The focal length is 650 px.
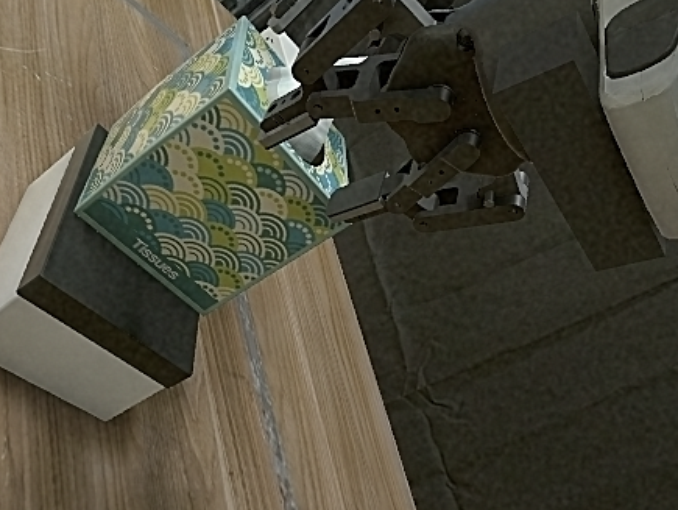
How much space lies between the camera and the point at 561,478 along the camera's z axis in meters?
0.690

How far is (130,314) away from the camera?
389 mm

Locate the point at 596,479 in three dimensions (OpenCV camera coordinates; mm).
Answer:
(275, 245, 671)

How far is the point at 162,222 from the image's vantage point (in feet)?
1.319

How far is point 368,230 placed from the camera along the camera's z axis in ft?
3.137

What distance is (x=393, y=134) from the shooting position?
0.989m

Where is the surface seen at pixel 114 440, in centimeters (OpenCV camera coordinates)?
(-15.5, 13.1, 43.3)

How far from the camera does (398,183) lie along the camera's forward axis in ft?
1.147

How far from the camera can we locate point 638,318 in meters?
0.716

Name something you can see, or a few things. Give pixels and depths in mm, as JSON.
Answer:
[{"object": "white box", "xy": [45, 345], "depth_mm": 381}, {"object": "black lid", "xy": [164, 332], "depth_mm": 406}, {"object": "tissue box", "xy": [197, 133], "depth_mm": 367}]

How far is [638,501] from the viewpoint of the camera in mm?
642
